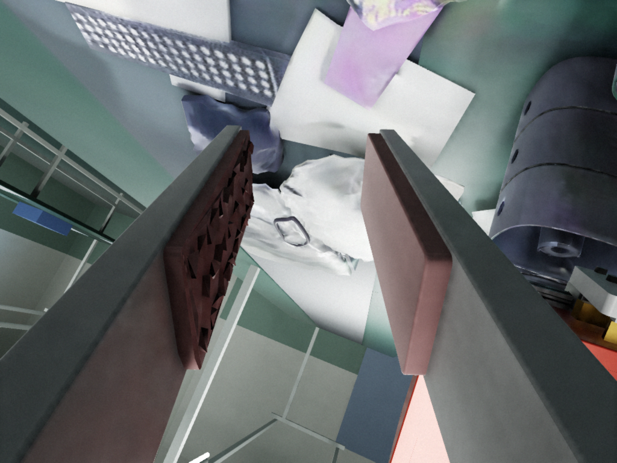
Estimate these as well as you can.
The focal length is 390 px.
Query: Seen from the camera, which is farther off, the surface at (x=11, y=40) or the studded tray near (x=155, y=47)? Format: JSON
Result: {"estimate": "surface at (x=11, y=40)"}
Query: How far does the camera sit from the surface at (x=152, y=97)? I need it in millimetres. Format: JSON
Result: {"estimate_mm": 576}
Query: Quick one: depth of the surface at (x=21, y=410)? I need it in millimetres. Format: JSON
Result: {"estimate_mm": 25}
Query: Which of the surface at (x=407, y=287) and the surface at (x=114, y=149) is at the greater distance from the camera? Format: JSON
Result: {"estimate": "surface at (x=114, y=149)"}
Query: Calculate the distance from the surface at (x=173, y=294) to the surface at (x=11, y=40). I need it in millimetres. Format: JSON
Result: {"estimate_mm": 746}
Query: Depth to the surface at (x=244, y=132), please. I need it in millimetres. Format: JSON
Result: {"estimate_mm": 87}
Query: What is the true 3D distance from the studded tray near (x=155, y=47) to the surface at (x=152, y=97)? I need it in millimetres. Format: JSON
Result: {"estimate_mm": 151}
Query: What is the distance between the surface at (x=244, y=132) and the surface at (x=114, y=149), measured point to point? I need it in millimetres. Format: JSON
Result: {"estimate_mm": 953}
